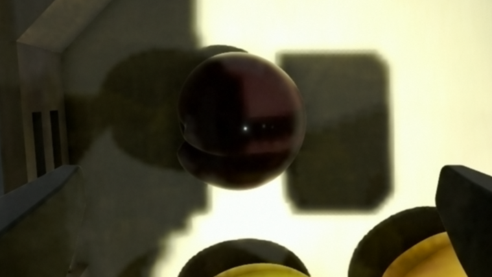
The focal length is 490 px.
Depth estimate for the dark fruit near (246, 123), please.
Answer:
The depth is 162 millimeters.
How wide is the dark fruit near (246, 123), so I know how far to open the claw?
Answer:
It measures about 46 millimeters.
